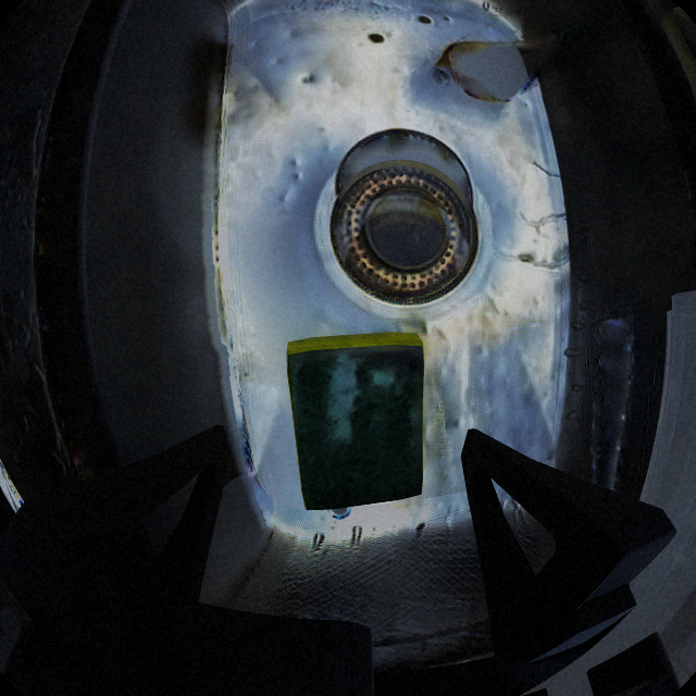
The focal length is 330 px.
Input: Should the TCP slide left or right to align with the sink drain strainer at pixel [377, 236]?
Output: right
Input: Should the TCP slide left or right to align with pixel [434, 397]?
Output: right
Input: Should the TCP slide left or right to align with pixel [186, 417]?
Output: left
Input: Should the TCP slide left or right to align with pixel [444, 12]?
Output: right
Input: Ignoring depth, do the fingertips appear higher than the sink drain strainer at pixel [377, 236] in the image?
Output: no
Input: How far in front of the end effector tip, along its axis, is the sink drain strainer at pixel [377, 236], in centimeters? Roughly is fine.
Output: 11 cm
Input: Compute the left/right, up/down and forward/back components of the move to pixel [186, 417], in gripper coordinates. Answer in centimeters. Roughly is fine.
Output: left 9 cm / down 3 cm / forward 5 cm
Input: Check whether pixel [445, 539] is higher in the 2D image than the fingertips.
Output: no
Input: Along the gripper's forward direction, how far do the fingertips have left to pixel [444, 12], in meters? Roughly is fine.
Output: 0.17 m
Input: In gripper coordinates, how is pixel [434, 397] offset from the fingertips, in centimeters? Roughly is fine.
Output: right 6 cm / down 4 cm / forward 9 cm
